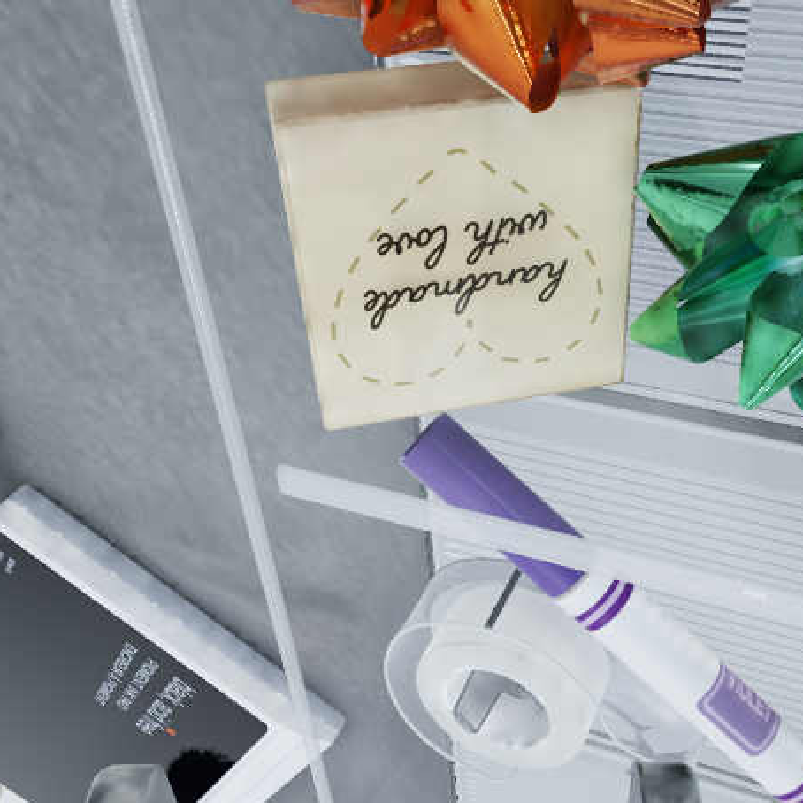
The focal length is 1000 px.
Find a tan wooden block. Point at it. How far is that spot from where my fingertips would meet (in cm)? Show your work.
Where the fingertips would meet: pixel (402, 786), depth ≈ 12.2 cm
Tan wooden block: pixel (476, 200), depth ≈ 14.4 cm
Ahead = object depth − fingertip depth = 14.4 − 12.2 = 2.2 cm
Right of the fingertips ≈ 0.9 cm
Down from the fingertips ≈ -7.8 cm
Total distance = √(ahead² + right² + down²) = √(2.2² + 0.9² + (-7.8)²) = 8.2 cm
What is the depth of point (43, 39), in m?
0.199
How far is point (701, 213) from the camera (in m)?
0.141
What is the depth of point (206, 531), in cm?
27.4
